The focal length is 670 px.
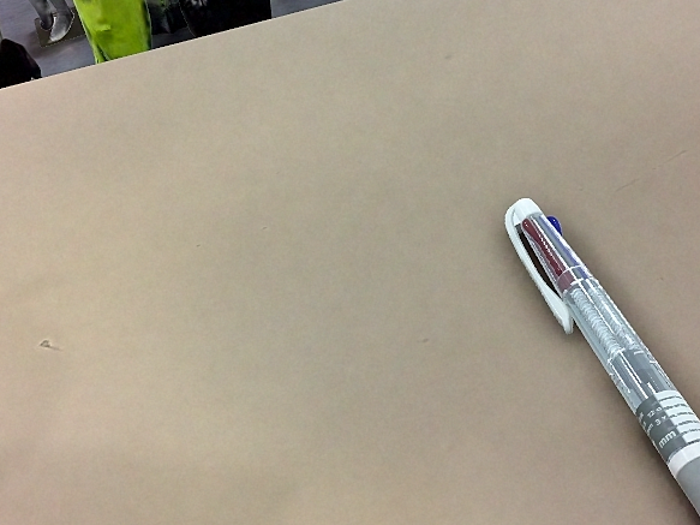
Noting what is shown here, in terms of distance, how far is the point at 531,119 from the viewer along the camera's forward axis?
24.8 cm

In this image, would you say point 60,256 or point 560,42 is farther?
point 560,42

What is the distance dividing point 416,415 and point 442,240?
0.064m

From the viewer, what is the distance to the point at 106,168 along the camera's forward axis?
27.3 centimetres

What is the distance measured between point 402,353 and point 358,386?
0.015m

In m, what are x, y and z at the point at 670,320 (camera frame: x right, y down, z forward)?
(0.081, 0.015, 0.170)

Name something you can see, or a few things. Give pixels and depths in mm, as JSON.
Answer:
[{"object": "pen", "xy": [677, 435], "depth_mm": 135}]

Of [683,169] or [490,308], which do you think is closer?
[490,308]

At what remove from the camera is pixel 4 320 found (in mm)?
213

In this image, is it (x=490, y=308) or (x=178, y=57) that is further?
(x=178, y=57)

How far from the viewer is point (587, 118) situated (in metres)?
0.243

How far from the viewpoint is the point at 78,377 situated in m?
0.189

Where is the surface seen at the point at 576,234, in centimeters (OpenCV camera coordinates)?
(6.7, -0.8, 19.9)

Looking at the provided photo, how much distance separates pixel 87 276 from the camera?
0.731 feet

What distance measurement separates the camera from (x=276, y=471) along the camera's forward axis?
156 mm

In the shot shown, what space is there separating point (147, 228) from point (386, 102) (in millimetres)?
108

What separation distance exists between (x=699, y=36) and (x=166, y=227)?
22.3 cm

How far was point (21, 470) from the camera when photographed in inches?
6.65
